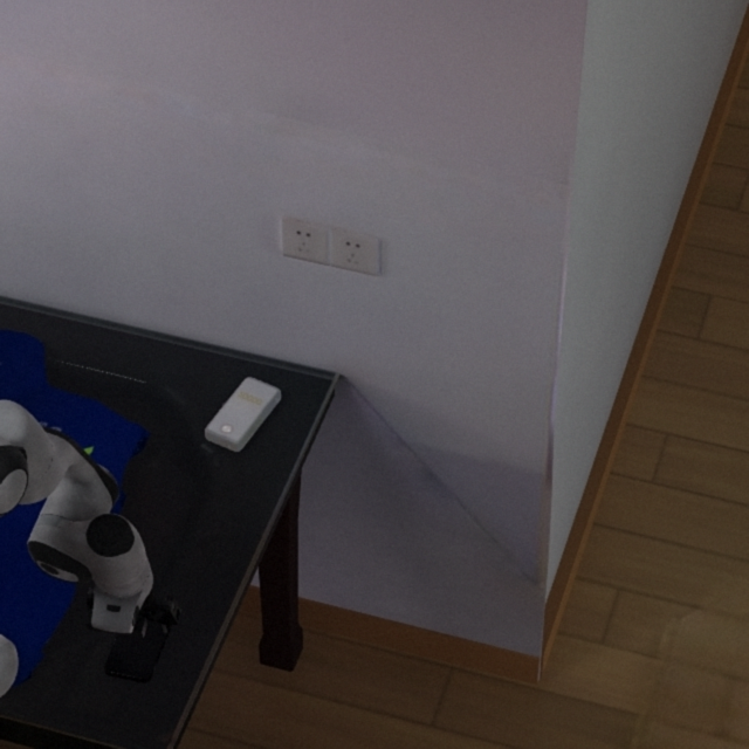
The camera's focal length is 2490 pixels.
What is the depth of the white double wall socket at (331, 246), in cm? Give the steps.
Real span ≈ 17.3 cm
Edges: (282, 236), (378, 257)
Span in pixels = √((378 − 282)² + (257 − 236)²) = 98 px
Depth = focal length × real span ÷ span in pixels = 2490 × 17.3 ÷ 98 = 439.6 cm
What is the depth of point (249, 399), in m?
4.385
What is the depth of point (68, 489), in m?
3.778
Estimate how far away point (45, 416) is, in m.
4.368
